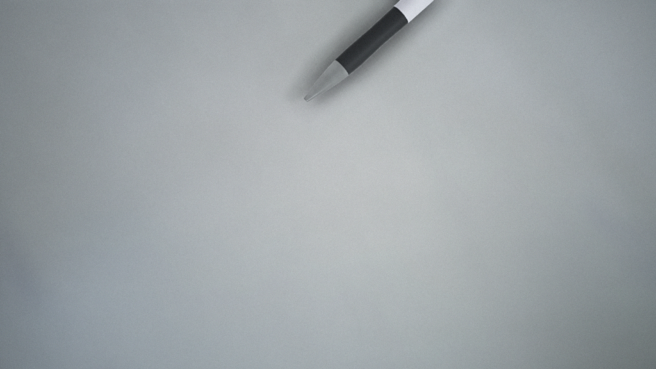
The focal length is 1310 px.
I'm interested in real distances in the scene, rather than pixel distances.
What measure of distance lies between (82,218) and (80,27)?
0.085 m

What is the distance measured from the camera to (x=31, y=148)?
56.6 centimetres

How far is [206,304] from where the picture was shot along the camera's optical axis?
55.3 centimetres

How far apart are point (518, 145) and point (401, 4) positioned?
0.079 m

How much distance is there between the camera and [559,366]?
0.548 meters

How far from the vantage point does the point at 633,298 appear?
55.2 centimetres

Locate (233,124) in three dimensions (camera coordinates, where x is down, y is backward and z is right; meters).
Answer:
(-0.026, -0.567, -0.041)

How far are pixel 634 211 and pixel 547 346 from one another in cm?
6.9

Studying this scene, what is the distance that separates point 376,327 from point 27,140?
0.558ft

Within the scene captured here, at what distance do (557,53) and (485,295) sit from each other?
111 millimetres

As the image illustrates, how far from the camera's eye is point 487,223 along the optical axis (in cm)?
55.8

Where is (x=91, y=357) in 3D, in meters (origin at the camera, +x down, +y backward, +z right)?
(0.072, -0.550, -0.099)

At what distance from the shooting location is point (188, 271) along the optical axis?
0.556 metres

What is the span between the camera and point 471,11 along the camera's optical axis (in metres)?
0.575

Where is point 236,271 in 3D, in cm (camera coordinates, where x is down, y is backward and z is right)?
(3.7, -55.6, -3.9)

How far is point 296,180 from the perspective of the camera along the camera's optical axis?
56.2 cm

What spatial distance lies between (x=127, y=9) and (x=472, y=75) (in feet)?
0.504

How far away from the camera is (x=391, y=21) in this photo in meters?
0.564
